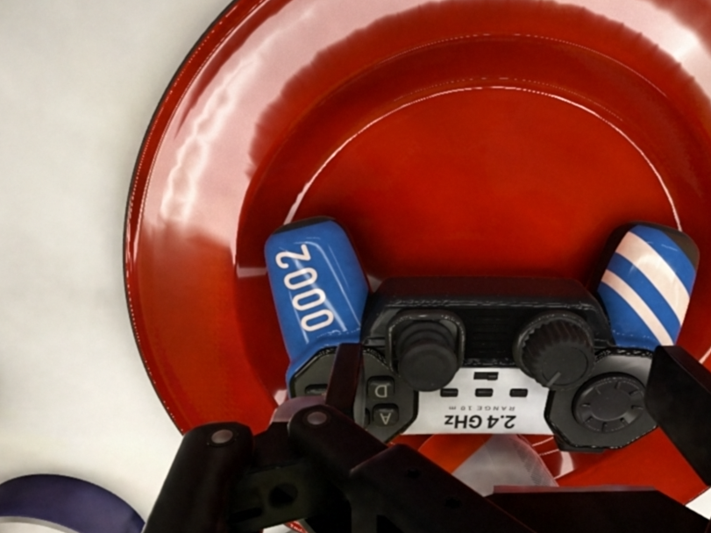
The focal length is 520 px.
> What's the move from fingertips to the small tape roll at [66, 501], per gripper axis?
18 cm to the left, 10 cm down and 4 cm forward
> Before approaching the spot at [107, 241], how far must I move horizontally and vertically to be lined up?
14 cm to the left and 2 cm up
> The spot at [108, 263], relative to the gripper: left side or right side?
Left
> To point my fingers straight at the spot at [108, 263], up or down in my image?
Up
